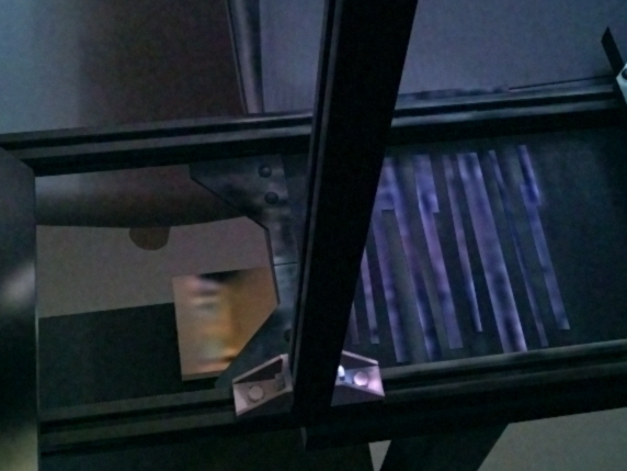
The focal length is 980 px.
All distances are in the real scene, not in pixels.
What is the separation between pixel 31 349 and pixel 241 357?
0.109 m

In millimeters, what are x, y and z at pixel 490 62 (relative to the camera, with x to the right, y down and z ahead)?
(117, -114, 641)

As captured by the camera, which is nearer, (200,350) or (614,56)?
(614,56)

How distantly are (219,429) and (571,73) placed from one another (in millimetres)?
333

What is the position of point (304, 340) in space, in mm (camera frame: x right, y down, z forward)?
(-4, 45, 413)

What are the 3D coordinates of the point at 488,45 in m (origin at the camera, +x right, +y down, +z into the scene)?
(0.116, -0.126, 0.649)

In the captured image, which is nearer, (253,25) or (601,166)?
(601,166)

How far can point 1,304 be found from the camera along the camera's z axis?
19.82 inches

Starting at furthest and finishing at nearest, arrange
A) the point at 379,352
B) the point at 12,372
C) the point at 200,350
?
the point at 200,350, the point at 379,352, the point at 12,372

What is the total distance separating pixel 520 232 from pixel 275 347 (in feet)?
0.536

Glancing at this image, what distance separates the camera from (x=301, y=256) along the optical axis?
37.8cm

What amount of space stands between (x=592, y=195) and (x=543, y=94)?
0.229ft

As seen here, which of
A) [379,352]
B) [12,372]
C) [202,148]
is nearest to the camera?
[12,372]

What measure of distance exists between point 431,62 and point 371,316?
0.627 feet

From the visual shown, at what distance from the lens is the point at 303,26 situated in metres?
0.648

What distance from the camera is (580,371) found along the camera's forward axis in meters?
0.512

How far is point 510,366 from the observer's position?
1.681ft

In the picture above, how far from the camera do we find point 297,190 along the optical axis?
583 mm

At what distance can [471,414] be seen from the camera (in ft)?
1.703

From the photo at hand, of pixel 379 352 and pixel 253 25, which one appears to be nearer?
pixel 379 352

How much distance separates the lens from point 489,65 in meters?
0.640

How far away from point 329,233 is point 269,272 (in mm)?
450

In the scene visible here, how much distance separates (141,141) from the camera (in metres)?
0.570
